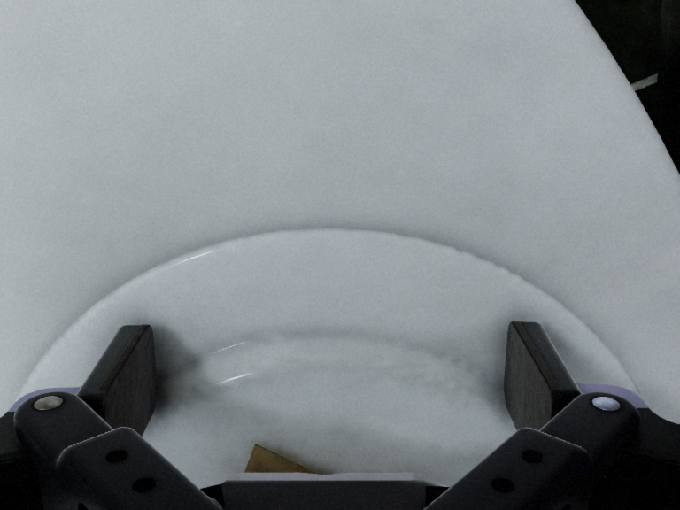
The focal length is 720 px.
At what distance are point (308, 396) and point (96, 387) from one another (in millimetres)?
51

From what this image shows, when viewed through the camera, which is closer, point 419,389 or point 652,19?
point 419,389

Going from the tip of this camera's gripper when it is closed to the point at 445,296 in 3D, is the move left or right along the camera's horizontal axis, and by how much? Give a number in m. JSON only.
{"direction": "right", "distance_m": 0.028}

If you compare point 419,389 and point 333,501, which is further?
point 419,389

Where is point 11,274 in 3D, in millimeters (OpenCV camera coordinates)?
(-81, 5, 177)

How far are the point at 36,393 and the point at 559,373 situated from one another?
105 mm

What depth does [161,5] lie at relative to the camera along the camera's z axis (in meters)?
0.16

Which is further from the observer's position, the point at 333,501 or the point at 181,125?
the point at 181,125

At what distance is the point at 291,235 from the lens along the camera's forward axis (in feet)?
0.56

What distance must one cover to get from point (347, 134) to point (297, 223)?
24mm

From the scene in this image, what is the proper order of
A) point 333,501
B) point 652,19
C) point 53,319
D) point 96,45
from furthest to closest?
point 652,19 → point 53,319 → point 96,45 → point 333,501

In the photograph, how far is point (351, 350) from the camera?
0.17 metres

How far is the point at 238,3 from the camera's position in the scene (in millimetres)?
156

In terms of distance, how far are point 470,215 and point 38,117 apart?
10.3 centimetres

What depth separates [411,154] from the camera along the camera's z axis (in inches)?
6.56

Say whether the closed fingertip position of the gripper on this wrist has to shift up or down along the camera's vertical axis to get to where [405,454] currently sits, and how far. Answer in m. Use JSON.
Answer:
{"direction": "down", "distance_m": 0.027}

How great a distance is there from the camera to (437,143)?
6.52 inches

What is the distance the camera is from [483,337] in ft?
0.57

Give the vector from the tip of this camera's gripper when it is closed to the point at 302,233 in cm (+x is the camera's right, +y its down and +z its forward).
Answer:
(-0.7, -2.7, -1.8)

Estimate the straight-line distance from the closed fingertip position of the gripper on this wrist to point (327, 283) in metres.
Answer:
0.02

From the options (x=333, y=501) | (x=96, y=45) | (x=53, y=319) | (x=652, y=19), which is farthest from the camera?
(x=652, y=19)

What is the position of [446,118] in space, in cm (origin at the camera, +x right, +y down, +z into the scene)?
(2.4, -3.1, 16.4)

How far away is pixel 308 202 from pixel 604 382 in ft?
0.29

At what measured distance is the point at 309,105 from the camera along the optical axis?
16.3 cm

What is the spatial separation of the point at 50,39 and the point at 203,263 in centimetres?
6.0

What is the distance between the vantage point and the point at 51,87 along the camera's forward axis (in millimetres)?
162

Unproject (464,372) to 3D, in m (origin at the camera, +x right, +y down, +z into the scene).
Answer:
(0.030, 0.029, 0.175)
